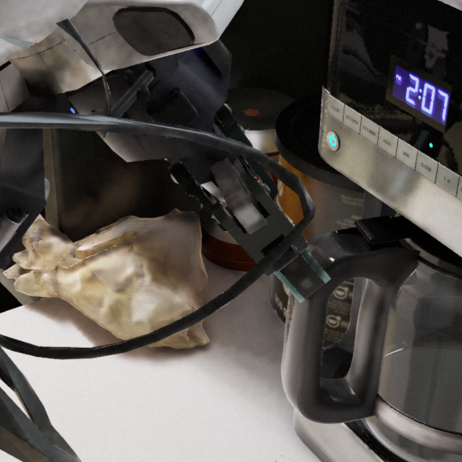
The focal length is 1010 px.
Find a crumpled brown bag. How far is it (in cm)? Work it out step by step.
Pixel: (150, 275)
Edges: (16, 279), (205, 272)
Size in the image = sqrt((205 - 16)^2 + (279 - 272)^2) = 189 px
Real size ≈ 15.8 cm
Distance from the camera = focal length * real size / size in the image = 1010 * 15.8 / 189 = 84.4 cm
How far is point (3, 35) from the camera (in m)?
0.323
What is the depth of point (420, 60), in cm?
51.6
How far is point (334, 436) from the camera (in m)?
0.689
